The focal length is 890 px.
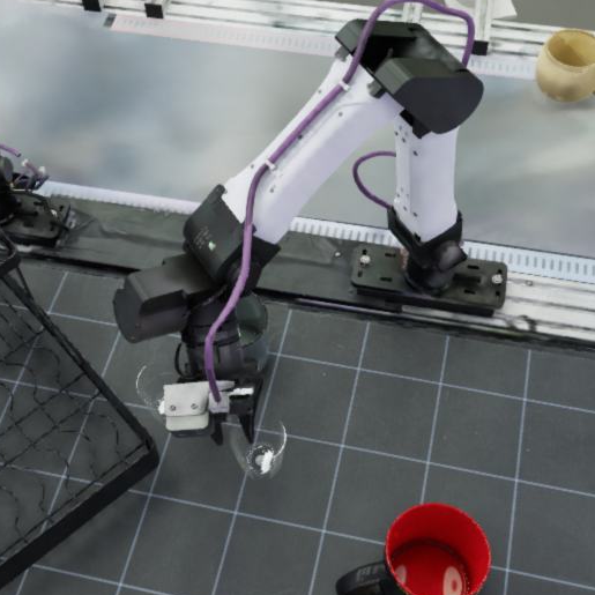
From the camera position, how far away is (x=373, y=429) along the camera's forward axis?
108.7cm

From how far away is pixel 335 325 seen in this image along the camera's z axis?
1171mm

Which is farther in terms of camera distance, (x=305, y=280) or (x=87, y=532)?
(x=305, y=280)

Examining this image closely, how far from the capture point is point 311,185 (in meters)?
0.841

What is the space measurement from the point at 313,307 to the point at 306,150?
0.427 metres

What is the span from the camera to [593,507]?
1026 mm

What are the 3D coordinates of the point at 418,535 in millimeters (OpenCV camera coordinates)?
(135, 264, 987)

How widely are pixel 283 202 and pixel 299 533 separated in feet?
1.319

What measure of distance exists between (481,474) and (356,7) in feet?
2.801

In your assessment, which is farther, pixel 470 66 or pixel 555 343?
pixel 470 66

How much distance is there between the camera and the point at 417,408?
110.1cm

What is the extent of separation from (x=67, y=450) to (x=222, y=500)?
8.01 inches

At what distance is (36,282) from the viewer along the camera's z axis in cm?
122.1

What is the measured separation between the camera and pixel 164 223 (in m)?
1.268

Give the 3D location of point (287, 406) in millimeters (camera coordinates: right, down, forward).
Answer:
(-13, 135, 1107)

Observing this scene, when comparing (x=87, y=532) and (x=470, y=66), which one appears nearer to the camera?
(x=87, y=532)

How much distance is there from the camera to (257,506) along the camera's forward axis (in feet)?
3.395
